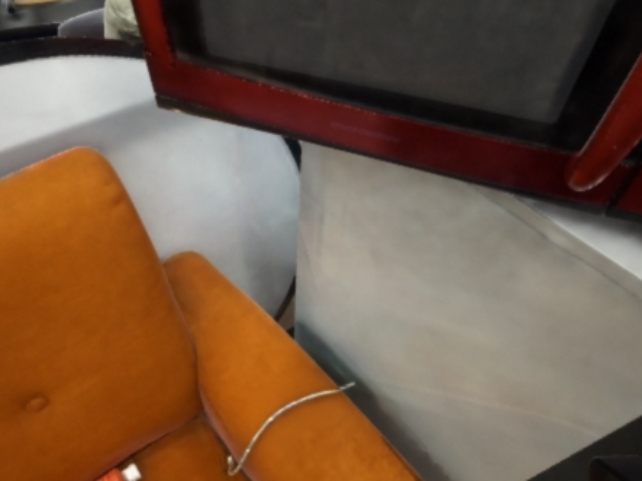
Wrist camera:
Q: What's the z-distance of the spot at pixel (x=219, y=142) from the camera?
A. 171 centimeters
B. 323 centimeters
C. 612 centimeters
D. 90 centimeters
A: D
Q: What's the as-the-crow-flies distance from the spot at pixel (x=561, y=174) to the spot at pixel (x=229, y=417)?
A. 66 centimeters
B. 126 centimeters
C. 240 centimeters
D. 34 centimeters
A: A
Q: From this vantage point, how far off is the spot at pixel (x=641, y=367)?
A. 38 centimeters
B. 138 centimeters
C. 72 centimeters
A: A
